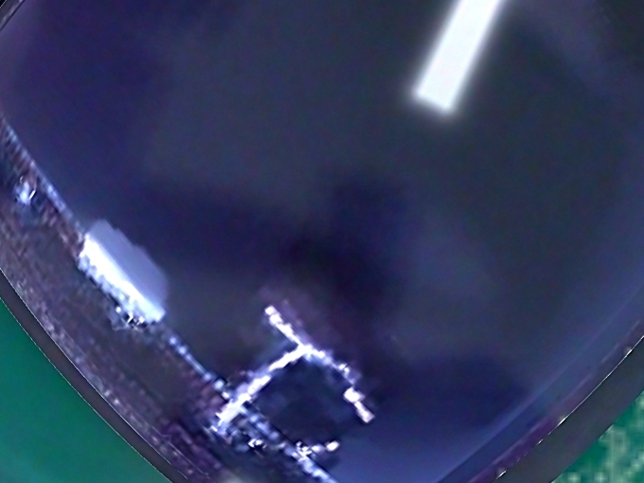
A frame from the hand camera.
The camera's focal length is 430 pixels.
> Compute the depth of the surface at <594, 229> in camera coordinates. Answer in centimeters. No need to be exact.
Roughly 7 centimetres.
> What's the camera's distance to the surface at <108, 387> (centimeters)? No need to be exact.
Roughly 8 centimetres.
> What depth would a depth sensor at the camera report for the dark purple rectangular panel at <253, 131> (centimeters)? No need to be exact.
Roughly 7 centimetres.
